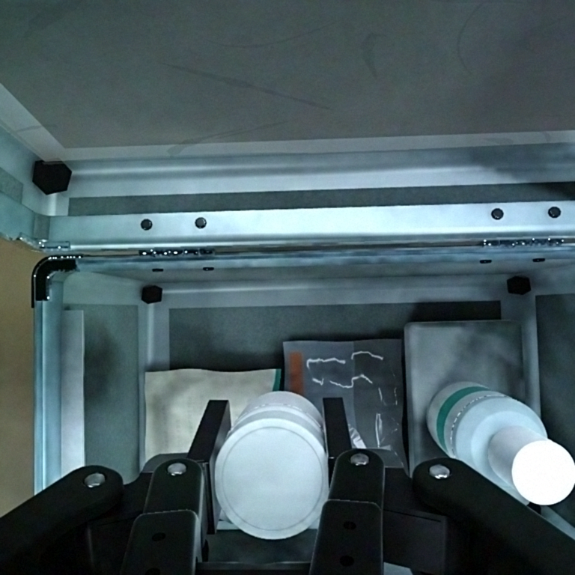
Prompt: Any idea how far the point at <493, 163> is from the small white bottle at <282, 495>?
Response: Approximately 0.142 meters.

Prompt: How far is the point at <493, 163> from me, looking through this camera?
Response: 0.186 meters from the camera.

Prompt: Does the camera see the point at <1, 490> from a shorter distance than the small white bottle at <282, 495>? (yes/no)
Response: no

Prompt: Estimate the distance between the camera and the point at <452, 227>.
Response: Roughly 0.182 meters.

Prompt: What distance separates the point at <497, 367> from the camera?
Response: The depth is 0.279 meters.

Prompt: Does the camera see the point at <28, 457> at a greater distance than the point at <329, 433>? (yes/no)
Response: yes

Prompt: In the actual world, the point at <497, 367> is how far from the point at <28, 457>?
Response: 0.296 meters or so.

